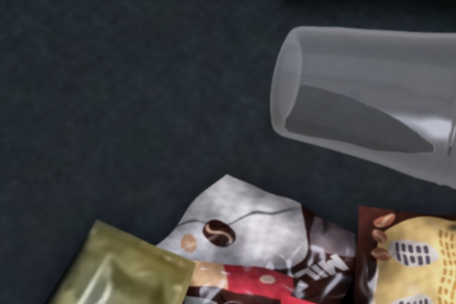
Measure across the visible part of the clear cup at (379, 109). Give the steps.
Actual size ≈ 4.7 cm
Endpoints: (377, 163), (383, 30)
Size in pixels = √((383 - 377)² + (163 - 30)²) = 133 px
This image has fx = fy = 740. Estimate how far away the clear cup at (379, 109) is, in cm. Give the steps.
Depth = focal length × actual size / size in pixels = 740 × 4.7 / 133 = 26.2 cm
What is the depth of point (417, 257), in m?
0.242
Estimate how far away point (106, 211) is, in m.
0.282
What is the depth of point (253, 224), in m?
0.256
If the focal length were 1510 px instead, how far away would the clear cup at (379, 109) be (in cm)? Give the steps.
Depth = focal length × actual size / size in pixels = 1510 × 4.7 / 133 = 53.4 cm
